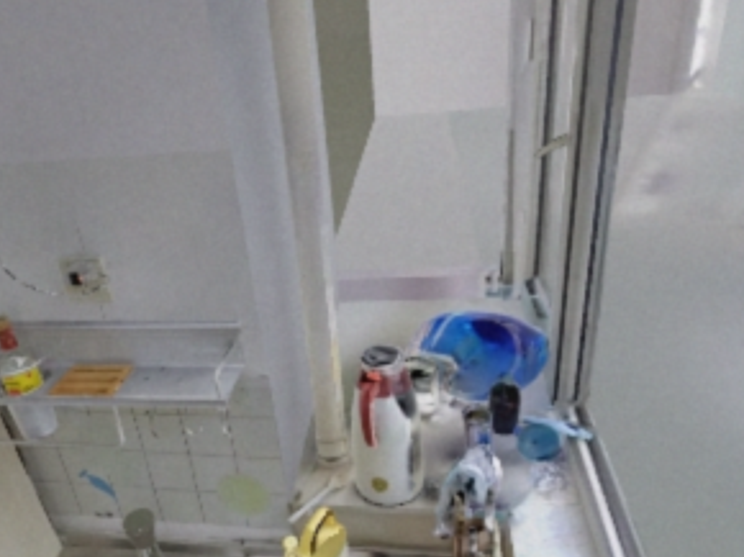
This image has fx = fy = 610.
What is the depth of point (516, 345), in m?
1.47
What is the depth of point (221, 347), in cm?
109.9
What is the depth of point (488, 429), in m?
1.27
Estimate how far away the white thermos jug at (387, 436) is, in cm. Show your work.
Real size ≈ 13.9 cm
Edge pixels: (352, 436), (423, 436)
Apparent size = 423 − 352 = 71 px
Depth = focal length × real size / apparent size = 610 × 13.9 / 71 = 119.4 cm
